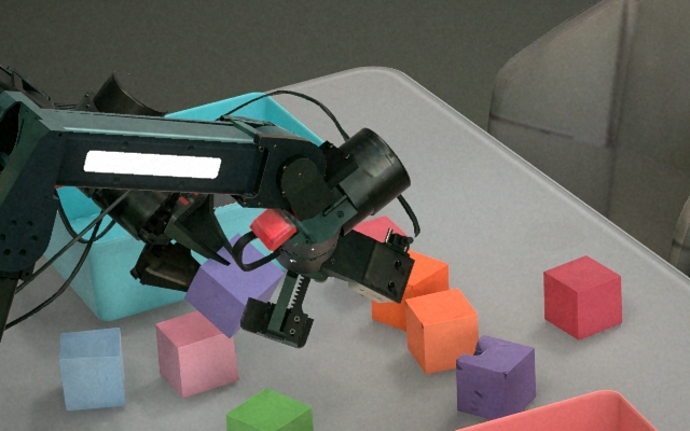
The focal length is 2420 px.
Query: Measure the pink block near (202, 365) to the red block near (584, 281), straight line. Give it in feet. Digits only.
Result: 1.3
Query: If I'm looking through this camera, how far away is the spot at (66, 338)? Give it in feet. Digits only.
Result: 8.1
Query: Please identify which of the pink block near (202, 365) and the spot at (303, 190) is nearest the camera.
Result: spot at (303, 190)
Query: What distance is the purple block near (490, 391) from the camera at? Give it in feet. Digits only.
Result: 7.9
